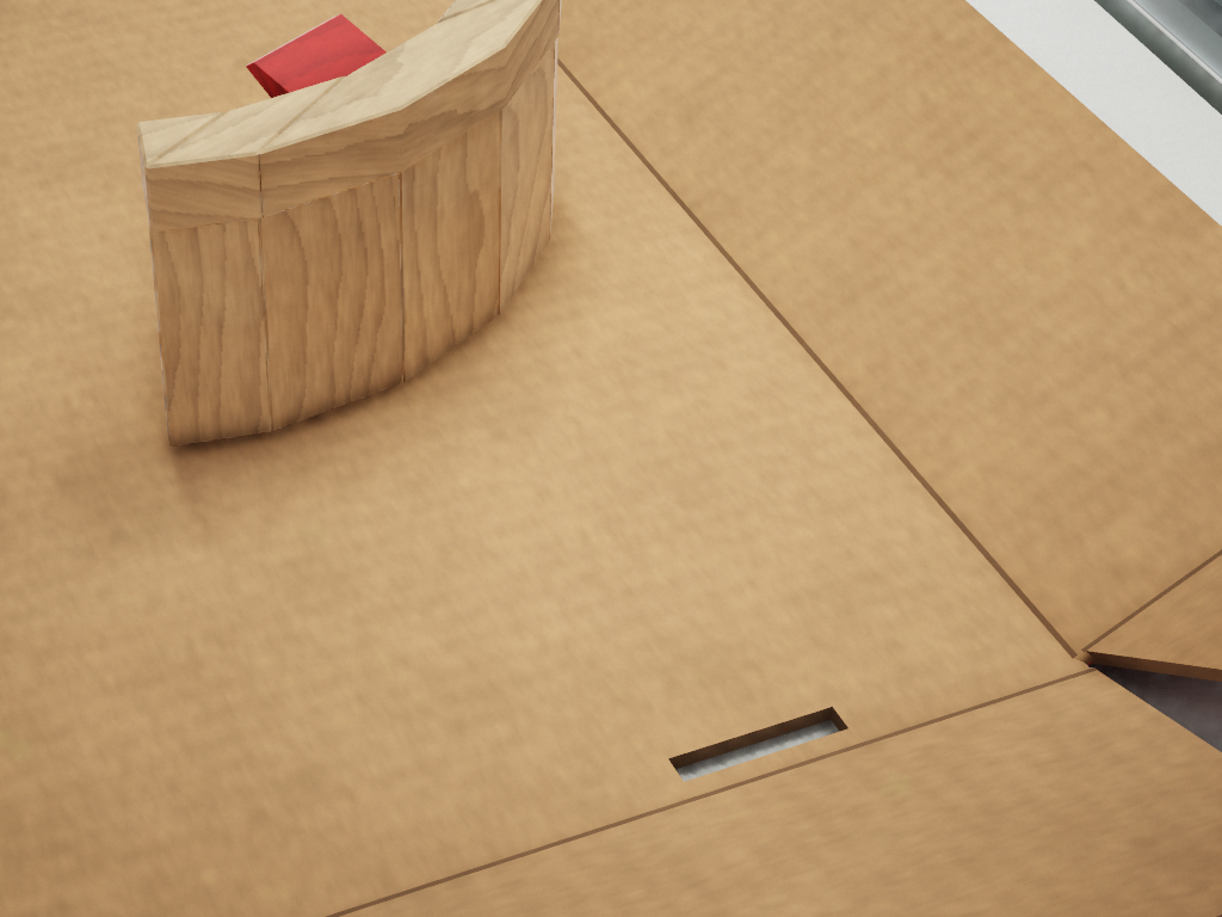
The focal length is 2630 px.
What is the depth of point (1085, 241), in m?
0.412
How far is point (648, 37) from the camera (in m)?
0.483
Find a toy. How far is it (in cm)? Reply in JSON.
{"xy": [344, 180], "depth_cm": 38.1}
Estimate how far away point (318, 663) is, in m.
0.362
